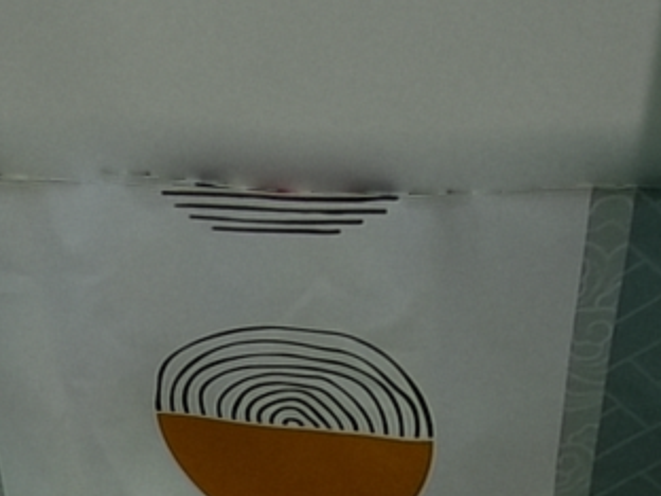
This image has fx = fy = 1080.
**Is the surface at (337, 482) nearer than 1000 millimetres to the camera or not?**
Yes

**Distance from the surface at (202, 179) to the surface at (28, 452)? (Unit: millimeters) Spell it out.**
Two hundred nineteen millimetres

**distance camera the surface at (28, 452)
(Unit: millimeters) Spell it out.**
Six hundred twenty-one millimetres

**Give me the range from the camera to the surface at (198, 179). (Unit: millimeters) Spell it out.**
Five hundred fifteen millimetres

**How far back from the lens is the surface at (43, 45)? (Unit: millimeters) Spell it out.**
Four hundred ninety-six millimetres

**Tell me how far into the scene the surface at (481, 422) sits, measured from the camera. (Unit: millimeters) Spell it out.**
Five hundred seventy-one millimetres

